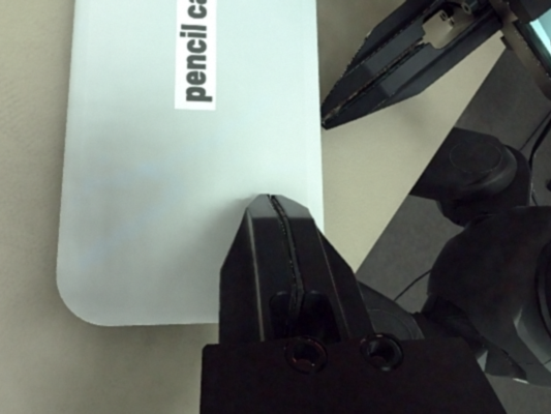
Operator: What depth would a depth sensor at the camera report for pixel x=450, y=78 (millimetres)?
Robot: ~237 millimetres
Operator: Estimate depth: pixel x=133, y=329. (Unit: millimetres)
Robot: ~150 millimetres
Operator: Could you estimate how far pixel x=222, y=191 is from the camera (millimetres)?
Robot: ~130 millimetres
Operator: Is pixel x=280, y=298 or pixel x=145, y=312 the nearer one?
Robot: Pixel x=280, y=298
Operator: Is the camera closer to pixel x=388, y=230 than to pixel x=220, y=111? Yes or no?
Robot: No
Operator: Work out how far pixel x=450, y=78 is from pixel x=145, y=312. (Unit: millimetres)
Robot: ~219 millimetres
